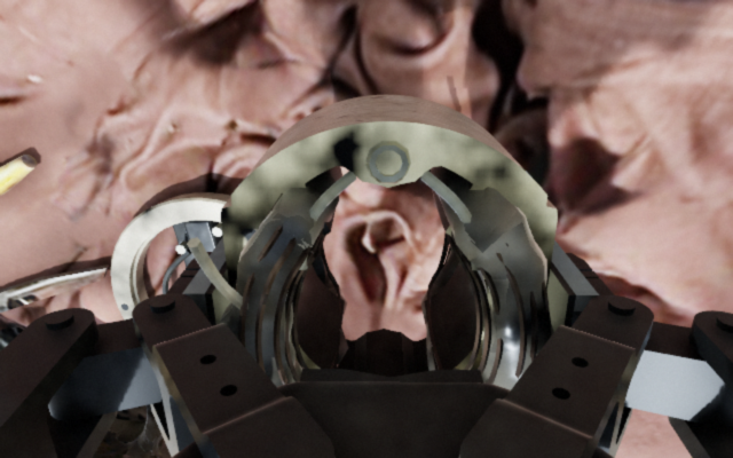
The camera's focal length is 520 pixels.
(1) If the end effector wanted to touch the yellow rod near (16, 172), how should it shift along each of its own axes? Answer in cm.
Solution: left: 16.6 cm, up: 0.3 cm and forward: 8.3 cm
